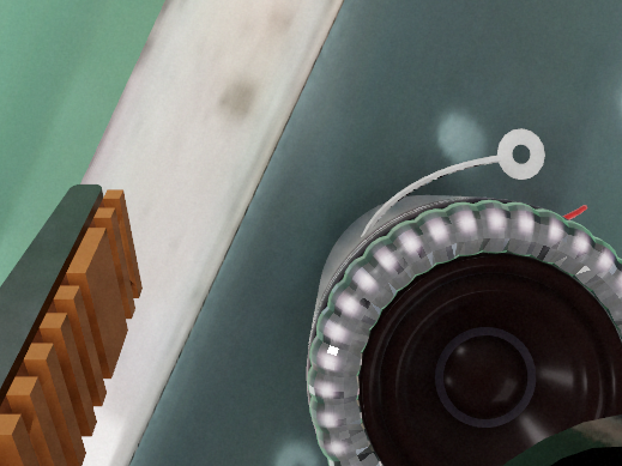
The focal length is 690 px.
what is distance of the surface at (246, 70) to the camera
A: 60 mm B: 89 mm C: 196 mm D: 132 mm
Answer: C
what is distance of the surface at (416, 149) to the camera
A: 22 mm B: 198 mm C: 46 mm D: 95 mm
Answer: B
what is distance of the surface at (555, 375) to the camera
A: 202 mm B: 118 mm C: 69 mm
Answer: B
